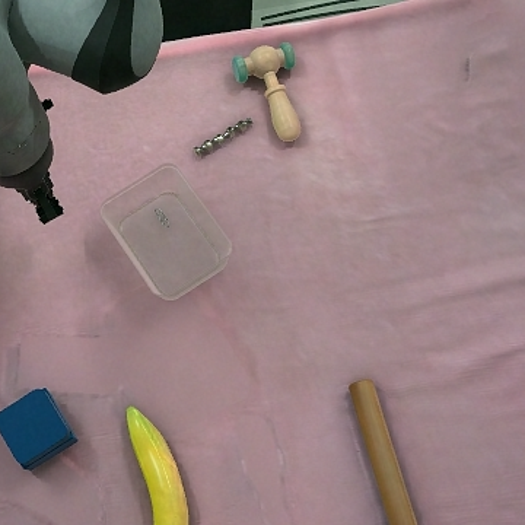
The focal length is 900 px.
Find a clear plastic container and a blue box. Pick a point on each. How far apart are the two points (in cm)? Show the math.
Clear plastic container: pixel (139, 235), depth ≈ 109.4 cm
Blue box: pixel (35, 432), depth ≈ 97.9 cm
Offset across the image ≈ 24.4 cm
Depth offset = 109.4 - 97.9 = 11.5 cm
Total distance = √(offset across the image² + depth offset²) = √(24.4² + 11.5²) = 27.0 cm
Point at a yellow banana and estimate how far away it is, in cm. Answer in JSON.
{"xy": [165, 511], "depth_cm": 96.2}
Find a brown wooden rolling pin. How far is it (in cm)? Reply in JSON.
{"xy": [401, 503], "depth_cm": 94.9}
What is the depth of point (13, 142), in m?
0.801
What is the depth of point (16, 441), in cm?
97.9
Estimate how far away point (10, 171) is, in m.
0.843
